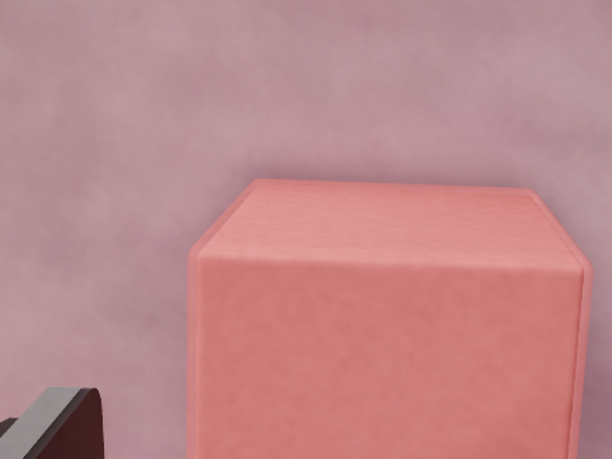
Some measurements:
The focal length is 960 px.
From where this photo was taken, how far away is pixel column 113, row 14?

9.0 inches

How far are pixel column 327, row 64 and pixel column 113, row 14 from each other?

2.0 inches

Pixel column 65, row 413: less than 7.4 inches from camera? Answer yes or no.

yes

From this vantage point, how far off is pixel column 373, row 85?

8.9 inches

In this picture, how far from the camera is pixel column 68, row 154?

9.4 inches

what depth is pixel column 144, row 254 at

9.5 inches

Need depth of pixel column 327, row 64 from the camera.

8.9 inches

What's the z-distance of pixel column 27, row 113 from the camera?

9.3 inches

